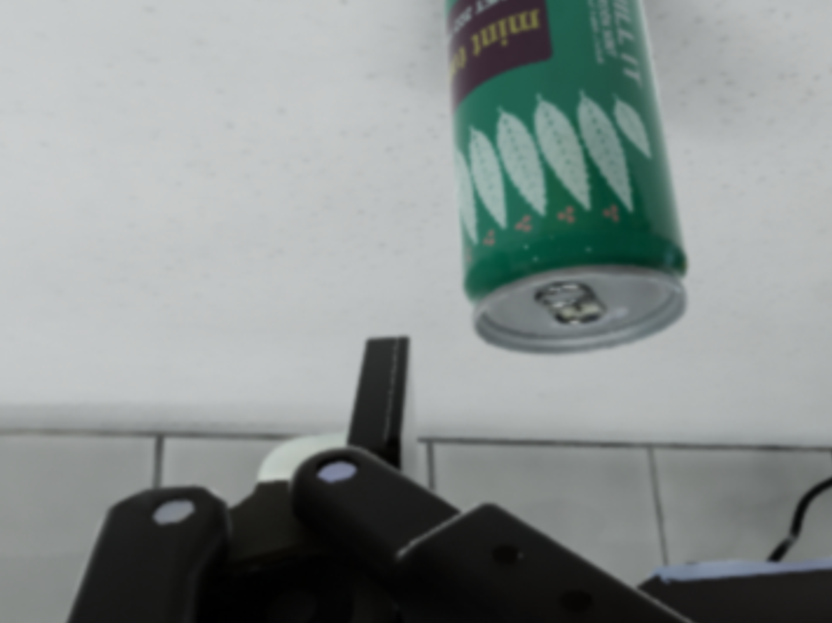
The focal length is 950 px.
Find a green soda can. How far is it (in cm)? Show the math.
Location: (528, 97)
Opposite edges: (452, 151), (665, 134)
Size in pixels = √((665 − 452)² + (151 − 134)²) = 214 px
Real size ≈ 5.5 cm
Distance from the camera = focal length × real size / size in pixels = 950 × 5.5 / 214 = 24.4 cm
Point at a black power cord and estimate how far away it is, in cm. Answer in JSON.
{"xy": [772, 558], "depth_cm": 72.2}
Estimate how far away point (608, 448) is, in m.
0.804
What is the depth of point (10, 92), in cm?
30.5
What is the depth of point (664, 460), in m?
0.820
